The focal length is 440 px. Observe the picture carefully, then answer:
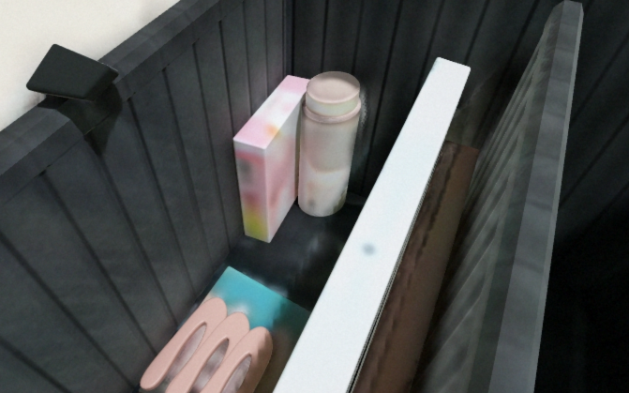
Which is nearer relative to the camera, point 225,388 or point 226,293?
point 225,388

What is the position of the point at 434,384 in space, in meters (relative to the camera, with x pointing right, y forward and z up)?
(0.027, 0.101, -0.042)

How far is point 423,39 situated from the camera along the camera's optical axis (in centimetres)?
18.1

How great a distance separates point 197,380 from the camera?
0.19 metres

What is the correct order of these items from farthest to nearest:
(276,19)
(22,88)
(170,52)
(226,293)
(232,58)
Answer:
(226,293), (276,19), (232,58), (170,52), (22,88)

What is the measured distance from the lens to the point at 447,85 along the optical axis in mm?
161

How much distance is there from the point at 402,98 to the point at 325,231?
0.08 metres

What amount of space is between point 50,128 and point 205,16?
6.2 centimetres

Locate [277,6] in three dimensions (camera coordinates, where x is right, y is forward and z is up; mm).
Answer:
(-15, 181, 78)

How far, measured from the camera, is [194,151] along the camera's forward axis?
16.1 centimetres

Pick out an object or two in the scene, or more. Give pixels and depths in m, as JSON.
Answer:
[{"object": "brown rectangular panel", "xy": [428, 233], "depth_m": 0.140}, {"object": "slim palette", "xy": [335, 350], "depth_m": 0.098}, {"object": "beige cosmetic container", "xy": [332, 137], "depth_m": 0.202}]

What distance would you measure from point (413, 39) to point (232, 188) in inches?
4.01

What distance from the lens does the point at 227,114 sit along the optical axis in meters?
0.17

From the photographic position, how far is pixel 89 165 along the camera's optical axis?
0.375ft

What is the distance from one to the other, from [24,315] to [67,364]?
0.107 feet

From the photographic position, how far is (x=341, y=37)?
0.641ft

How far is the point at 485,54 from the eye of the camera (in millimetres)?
175
